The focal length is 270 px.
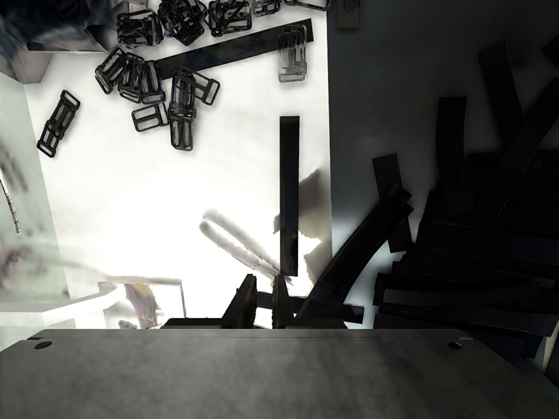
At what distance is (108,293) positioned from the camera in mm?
277

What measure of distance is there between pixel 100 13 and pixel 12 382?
0.262m

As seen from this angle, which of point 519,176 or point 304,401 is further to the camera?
point 519,176

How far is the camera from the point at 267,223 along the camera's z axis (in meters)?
0.251

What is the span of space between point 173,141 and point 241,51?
0.321 ft

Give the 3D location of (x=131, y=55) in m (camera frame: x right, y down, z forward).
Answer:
(-0.135, -0.140, 0.247)

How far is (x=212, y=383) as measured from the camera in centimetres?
6.8

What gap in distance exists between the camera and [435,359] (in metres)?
0.077

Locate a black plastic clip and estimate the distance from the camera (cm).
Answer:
(208, 88), 23.3 cm

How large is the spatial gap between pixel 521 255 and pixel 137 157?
335 millimetres

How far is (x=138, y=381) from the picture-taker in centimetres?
6.8

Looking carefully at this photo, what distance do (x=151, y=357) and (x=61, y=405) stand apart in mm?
21

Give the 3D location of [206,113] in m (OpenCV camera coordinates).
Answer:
(-0.066, -0.087, 0.243)

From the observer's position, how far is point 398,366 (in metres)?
0.074

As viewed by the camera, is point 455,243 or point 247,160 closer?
point 455,243

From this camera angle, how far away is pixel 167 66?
0.240 m

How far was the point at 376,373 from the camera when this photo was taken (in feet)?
0.234

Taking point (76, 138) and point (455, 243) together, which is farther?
point (76, 138)

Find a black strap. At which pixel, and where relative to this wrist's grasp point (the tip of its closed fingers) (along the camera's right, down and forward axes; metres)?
[201, 60], offset (-0.058, -0.186, 0.046)
